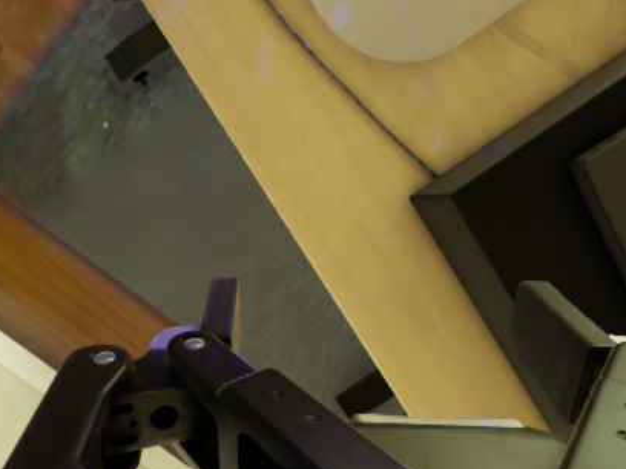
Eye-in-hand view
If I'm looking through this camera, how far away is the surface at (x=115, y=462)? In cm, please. 10.7 cm.
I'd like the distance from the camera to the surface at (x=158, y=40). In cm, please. 126.8 cm.
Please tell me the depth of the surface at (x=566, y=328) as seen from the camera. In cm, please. 13.6 cm.
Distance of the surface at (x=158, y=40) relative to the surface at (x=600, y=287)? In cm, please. 111.5 cm.
